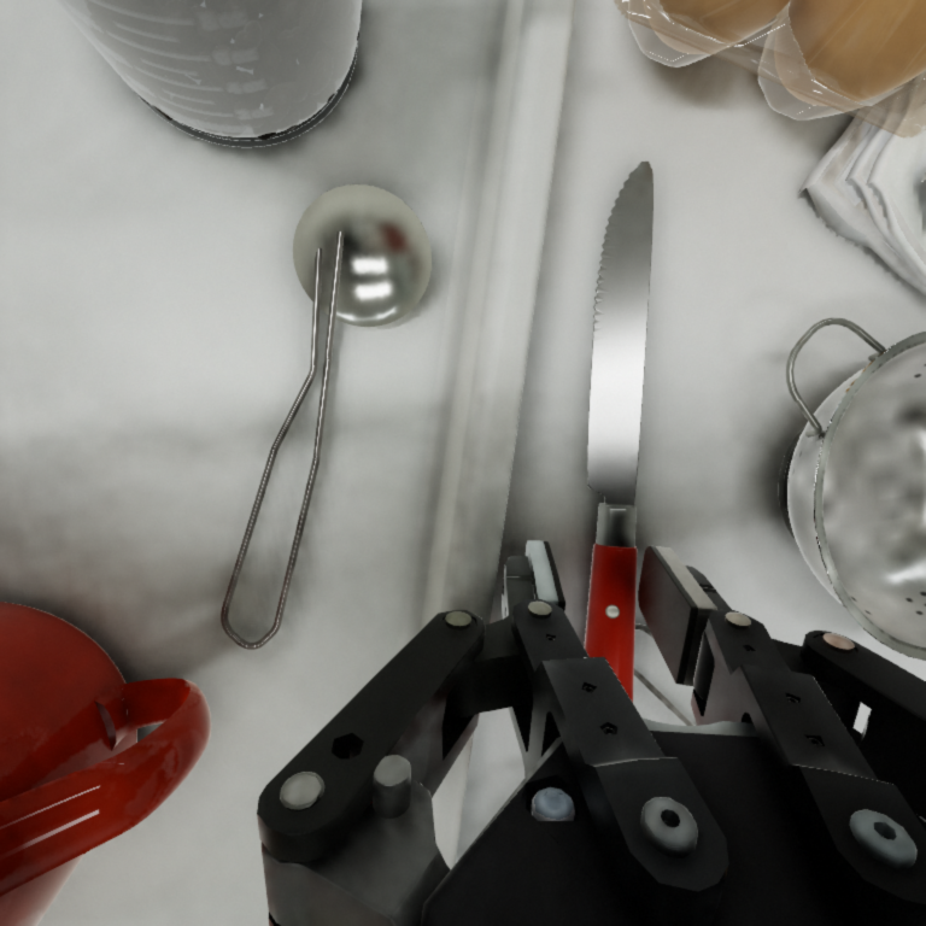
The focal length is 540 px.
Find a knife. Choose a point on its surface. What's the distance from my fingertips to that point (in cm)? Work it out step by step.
Where the fingertips would meet: at (592, 572), depth ~ 16.9 cm
Knife: at (608, 403), depth ~ 17.8 cm
Forward = object depth - fingertip depth = 17.8 - 16.9 = 0.9 cm
Right of the fingertips ~ 0.7 cm
Down from the fingertips ~ -5.3 cm
Distance = sqrt(forward**2 + right**2 + down**2) = sqrt(0.9**2 + 0.7**2 + (-5.3)**2) = 5.4 cm
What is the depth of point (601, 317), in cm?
17.8
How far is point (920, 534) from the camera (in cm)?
19.4
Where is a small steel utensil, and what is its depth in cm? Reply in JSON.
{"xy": [382, 258], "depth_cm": 15.9}
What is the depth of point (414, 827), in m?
0.079
